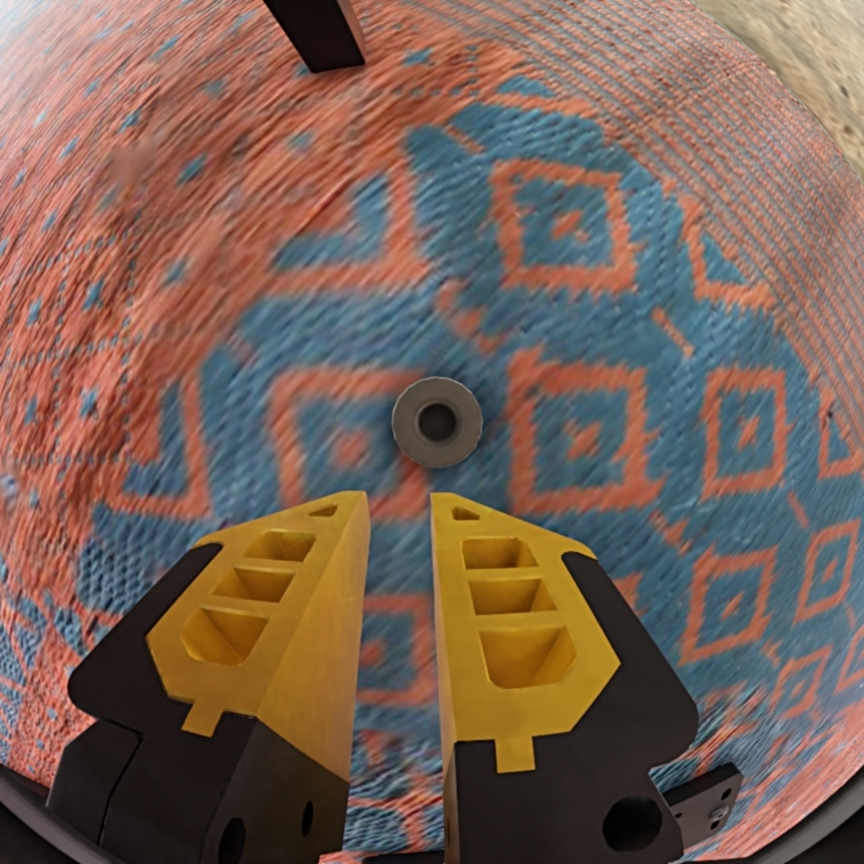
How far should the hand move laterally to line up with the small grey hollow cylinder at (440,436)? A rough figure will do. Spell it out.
One centimetre right.

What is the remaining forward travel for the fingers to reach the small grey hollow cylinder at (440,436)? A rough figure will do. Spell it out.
Three centimetres.

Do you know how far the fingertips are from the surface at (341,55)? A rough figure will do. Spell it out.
Fifteen centimetres.

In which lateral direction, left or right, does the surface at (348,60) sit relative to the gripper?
Left.

